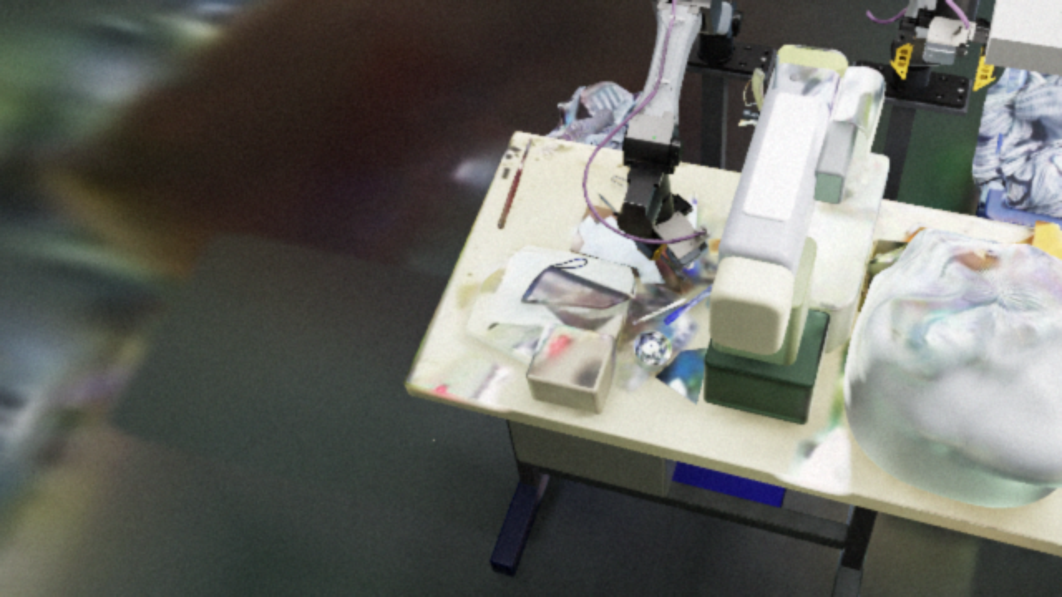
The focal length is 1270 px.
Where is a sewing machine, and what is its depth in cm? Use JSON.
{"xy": [792, 213], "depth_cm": 167.9}
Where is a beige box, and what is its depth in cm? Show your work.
Location: (583, 377)
Opposite edges: (531, 358), (613, 377)
Size in pixels = sqrt((613 - 531)^2 + (377 - 358)^2) = 84 px
Actual size: about 13.1 cm
Distance from the camera = focal length * actual size / size in pixels = 1270 * 13.1 / 84 = 198.1 cm
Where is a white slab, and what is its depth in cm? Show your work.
Location: (511, 335)
Opposite edges: (479, 290), (623, 326)
Size in pixels = sqrt((623 - 479)^2 + (326 - 290)^2) = 148 px
Actual size: about 24.7 cm
Distance from the camera = focal length * actual size / size in pixels = 1270 * 24.7 / 148 = 212.0 cm
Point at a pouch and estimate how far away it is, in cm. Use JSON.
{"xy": [561, 289], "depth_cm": 205.9}
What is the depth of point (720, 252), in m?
1.675
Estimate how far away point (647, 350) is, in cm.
196.9
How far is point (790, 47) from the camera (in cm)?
184.4
